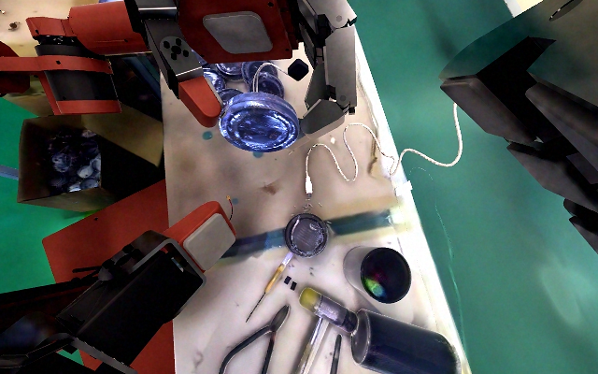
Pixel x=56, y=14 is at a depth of 402mm.
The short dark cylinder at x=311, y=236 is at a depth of 312mm.
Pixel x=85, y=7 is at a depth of 244mm.
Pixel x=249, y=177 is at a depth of 361mm.
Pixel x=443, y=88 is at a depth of 75mm.
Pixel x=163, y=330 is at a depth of 657mm.
